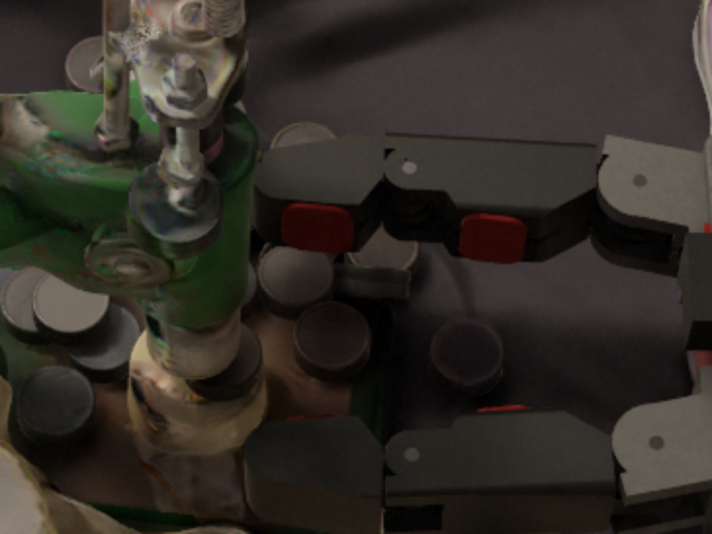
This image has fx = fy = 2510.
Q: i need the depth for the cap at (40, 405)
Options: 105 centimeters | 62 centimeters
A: 105 centimeters
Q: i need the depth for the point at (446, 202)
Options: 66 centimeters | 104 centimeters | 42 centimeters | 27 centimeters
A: 104 centimeters
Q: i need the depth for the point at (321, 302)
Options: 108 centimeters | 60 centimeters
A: 108 centimeters
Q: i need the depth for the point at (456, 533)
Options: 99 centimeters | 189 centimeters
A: 99 centimeters
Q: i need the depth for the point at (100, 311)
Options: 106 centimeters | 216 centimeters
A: 106 centimeters
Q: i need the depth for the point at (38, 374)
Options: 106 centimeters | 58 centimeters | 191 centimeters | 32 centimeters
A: 106 centimeters
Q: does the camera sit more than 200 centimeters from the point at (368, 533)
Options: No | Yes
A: No
